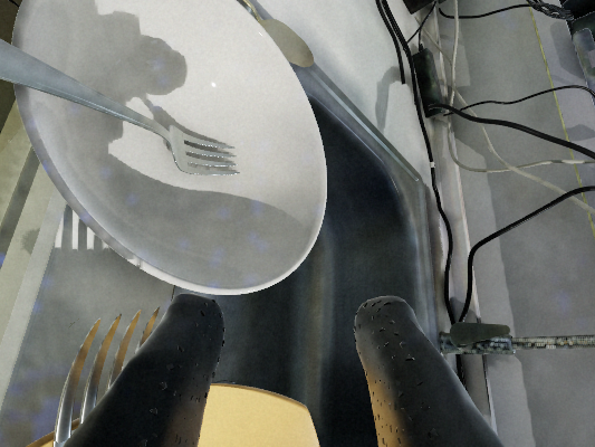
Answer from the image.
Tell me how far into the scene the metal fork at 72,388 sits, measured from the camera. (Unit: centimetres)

10.3 cm

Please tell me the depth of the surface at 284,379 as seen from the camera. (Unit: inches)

21.5 in

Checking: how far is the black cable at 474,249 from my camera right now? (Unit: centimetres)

52.5 cm

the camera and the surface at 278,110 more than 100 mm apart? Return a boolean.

True

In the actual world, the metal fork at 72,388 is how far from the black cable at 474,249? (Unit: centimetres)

53.4 cm

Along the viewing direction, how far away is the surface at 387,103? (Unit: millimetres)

572 mm

